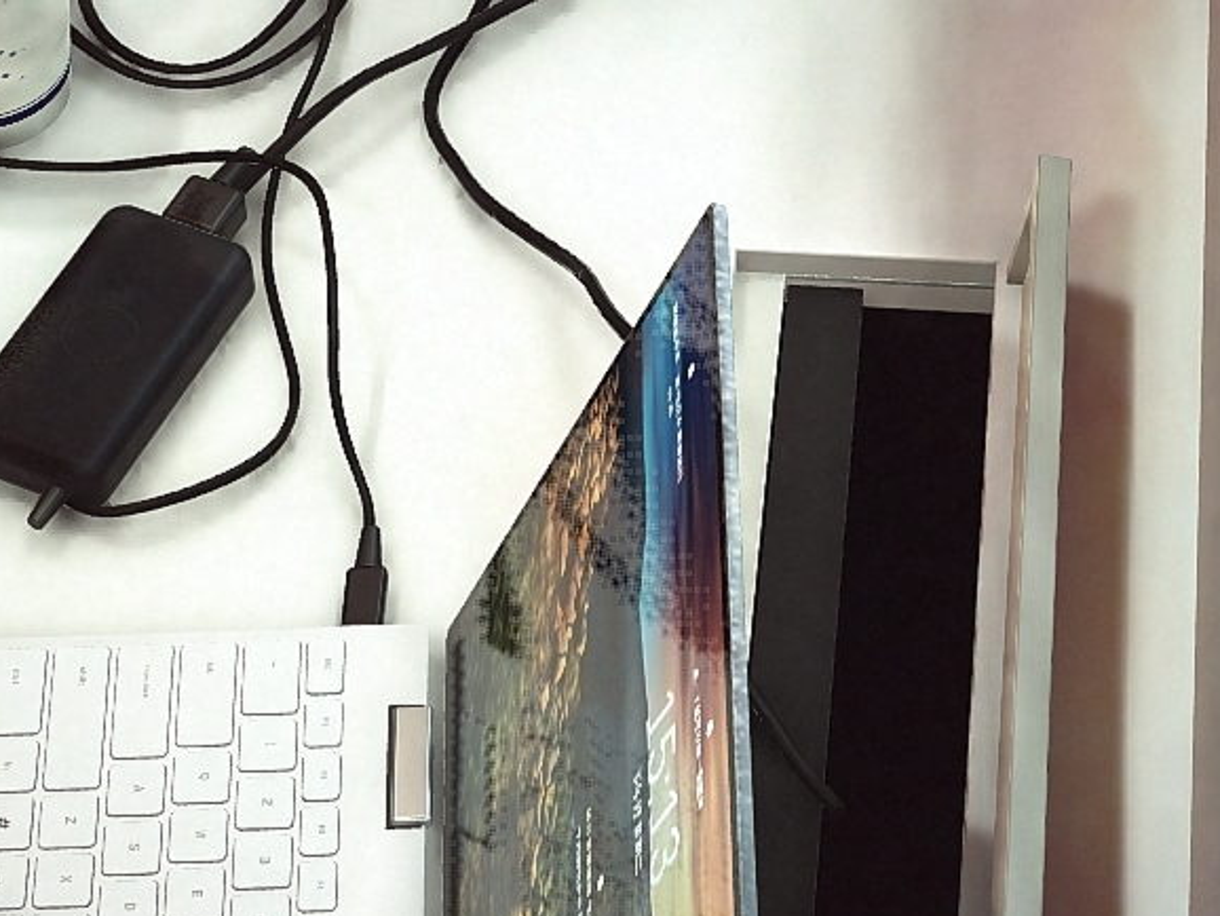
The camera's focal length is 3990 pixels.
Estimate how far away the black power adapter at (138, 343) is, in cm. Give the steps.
Physical size ≈ 5.3 cm
Edges: (55, 280), (191, 383)
Size in the image = sqrt((191 - 55)^2 + (383 - 280)^2) = 171 px
Depth = focal length * physical size / size in the image = 3990 * 5.3 / 171 = 123.7 cm
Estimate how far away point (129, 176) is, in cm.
125.5
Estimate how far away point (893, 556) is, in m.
1.327
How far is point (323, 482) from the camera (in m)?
1.178
